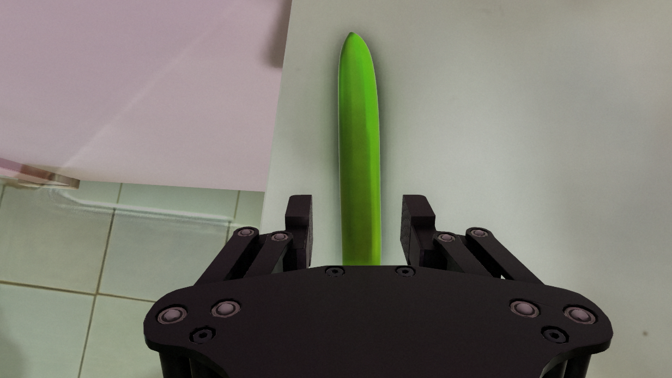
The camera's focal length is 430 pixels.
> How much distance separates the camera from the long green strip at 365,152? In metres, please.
0.193 m
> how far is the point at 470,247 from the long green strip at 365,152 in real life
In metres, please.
0.080 m
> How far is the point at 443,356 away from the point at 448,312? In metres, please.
0.012 m
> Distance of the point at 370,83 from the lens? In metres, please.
0.199 m
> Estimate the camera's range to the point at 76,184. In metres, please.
1.197 m
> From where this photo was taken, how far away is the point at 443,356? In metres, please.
0.074 m
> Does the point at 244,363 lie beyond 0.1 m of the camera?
no
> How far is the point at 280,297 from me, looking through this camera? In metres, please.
0.090 m
